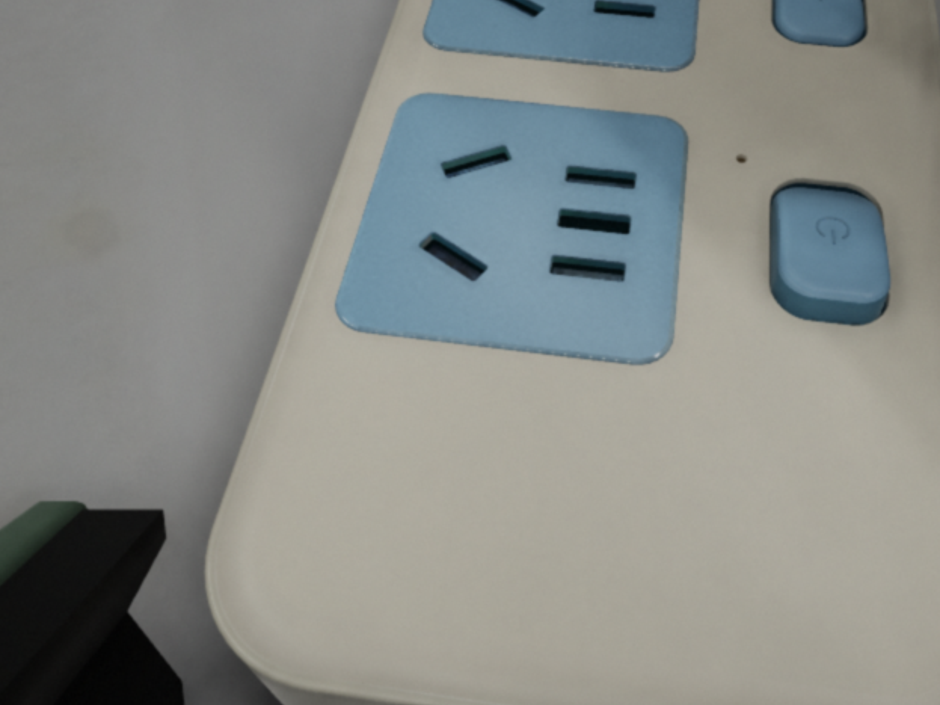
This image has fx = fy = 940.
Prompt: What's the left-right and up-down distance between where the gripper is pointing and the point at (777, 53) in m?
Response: right 0.03 meters; up 0.05 meters

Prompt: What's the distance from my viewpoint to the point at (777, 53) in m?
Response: roughly 0.12 meters

